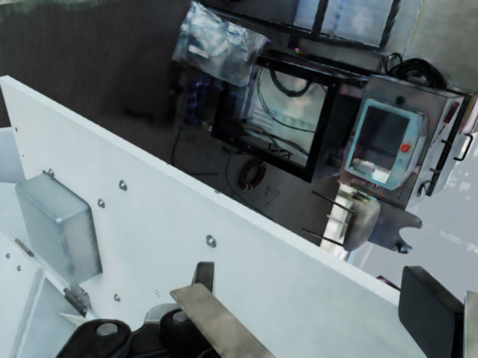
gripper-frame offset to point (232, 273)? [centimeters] Move 2.8 centimeters left, 4.4 centimeters down and 10.3 centimeters forward.
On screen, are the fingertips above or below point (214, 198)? In the picture, the fingertips are below point (214, 198).
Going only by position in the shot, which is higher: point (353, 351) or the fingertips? In the shot, the fingertips appear higher than point (353, 351).
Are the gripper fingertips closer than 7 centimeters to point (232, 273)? No
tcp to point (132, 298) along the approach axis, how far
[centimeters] Approx. 22.1 centimeters.
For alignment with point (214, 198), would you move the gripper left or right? Left, no doubt.
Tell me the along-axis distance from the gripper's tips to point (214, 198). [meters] Something like 0.099 meters.
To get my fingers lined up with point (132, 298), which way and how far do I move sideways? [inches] Should be 4.8 inches left.
